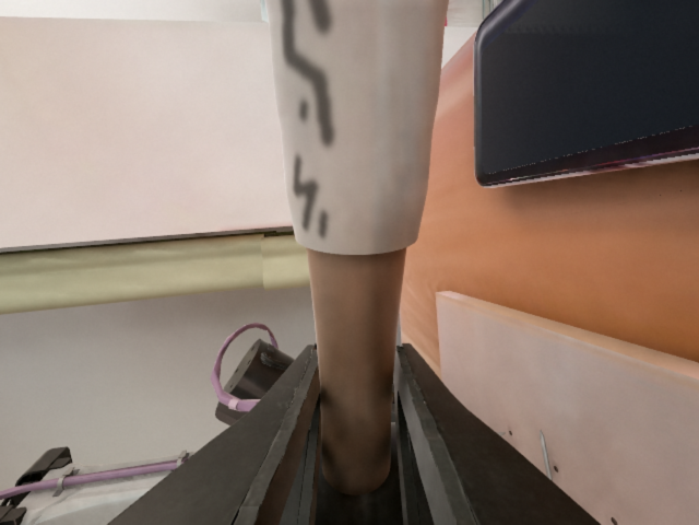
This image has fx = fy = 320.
> In this picture, how far from the camera is the spot at pixel (464, 117)?
1. 41.1 cm
2. 20.7 cm
2
> In this picture, how far from the camera is the spot at pixel (501, 154)?
1. 26.8 cm
2. 15.0 cm
2
> In this picture, how far from the camera is the spot at pixel (512, 200)?
1. 16.9 cm
2. 36.1 cm
3. 24.7 cm
1
> In this picture, how far from the camera is the spot at pixel (542, 378)?
1. 14.3 cm
2. 63.2 cm
3. 30.1 cm
1
> In this picture, how far from the camera is the spot at pixel (613, 126)?
1. 9.8 cm
2. 6.9 cm
1
> In this picture, how far from the camera is the spot at pixel (406, 346)?
1. 4.5 cm
2. 9.5 cm
2
> Any idea how far the spot at pixel (501, 154) is from the spot at pixel (542, 378)?
1. 3.3 cm
2. 4.8 cm
3. 10.4 cm
4. 7.1 cm
3
